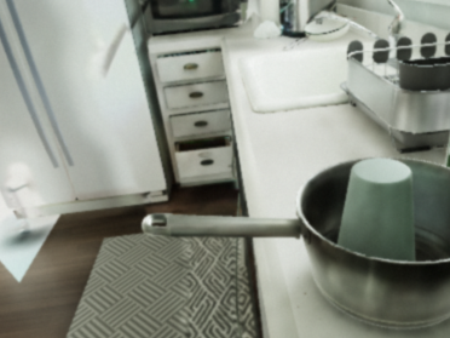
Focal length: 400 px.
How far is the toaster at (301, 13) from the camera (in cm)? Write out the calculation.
Physical size ≈ 26.1 cm
Endpoints: (279, 16), (337, 9)
Apparent size = √((337 − 279)² + (16 − 9)²) = 58 px
Distance = focal length × physical size ÷ apparent size = 400 × 26.1 ÷ 58 = 180.0 cm
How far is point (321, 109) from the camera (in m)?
0.947
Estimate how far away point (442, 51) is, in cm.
117.0
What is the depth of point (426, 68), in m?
0.617
